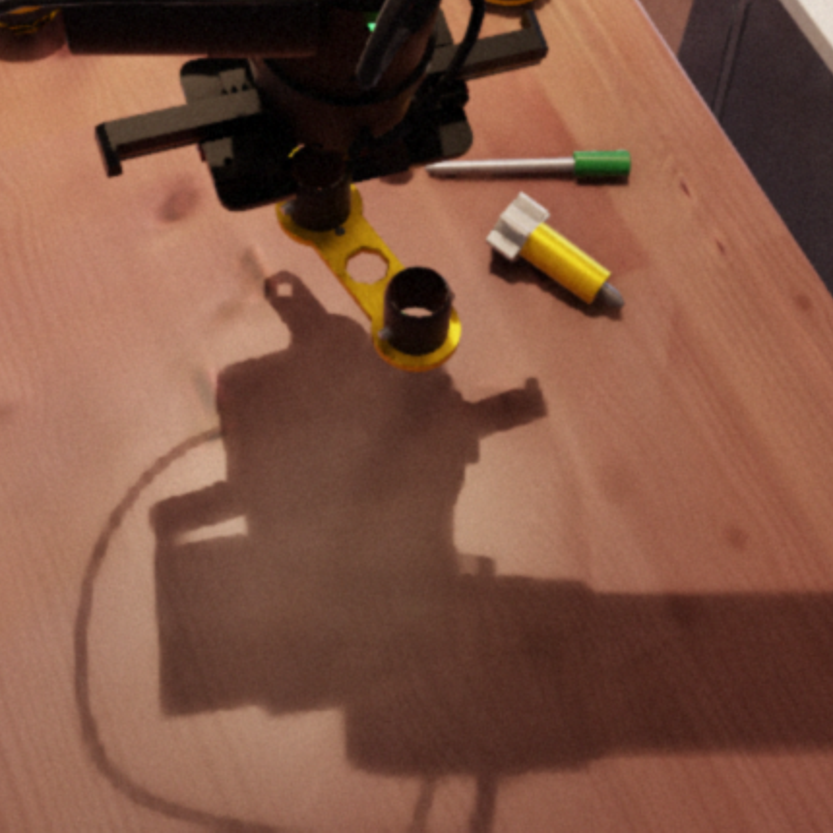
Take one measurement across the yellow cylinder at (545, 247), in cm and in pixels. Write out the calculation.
Actual size ≈ 7.5 cm
Edges: (501, 215), (622, 305)
Size in pixels = √((622 − 501)² + (305 − 215)²) = 151 px
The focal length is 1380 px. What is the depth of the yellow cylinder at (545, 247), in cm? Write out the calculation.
Distance = focal length × actual size / size in pixels = 1380 × 7.5 / 151 = 68.5 cm
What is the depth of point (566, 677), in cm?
60.7
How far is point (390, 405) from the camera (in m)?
0.658
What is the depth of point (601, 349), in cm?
68.9
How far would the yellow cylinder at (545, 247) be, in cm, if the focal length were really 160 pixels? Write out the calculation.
Distance = focal length × actual size / size in pixels = 160 × 7.5 / 151 = 7.9 cm
